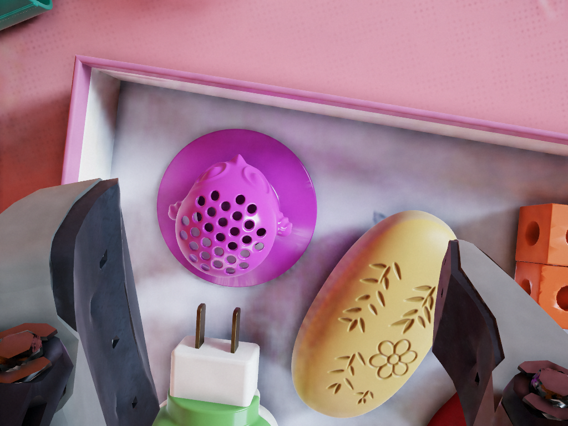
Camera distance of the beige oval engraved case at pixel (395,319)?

150 millimeters.

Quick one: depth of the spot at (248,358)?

159 millimeters.

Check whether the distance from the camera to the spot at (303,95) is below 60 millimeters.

No.

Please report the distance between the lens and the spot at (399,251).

147 millimeters.

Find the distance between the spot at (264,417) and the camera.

167 millimeters.

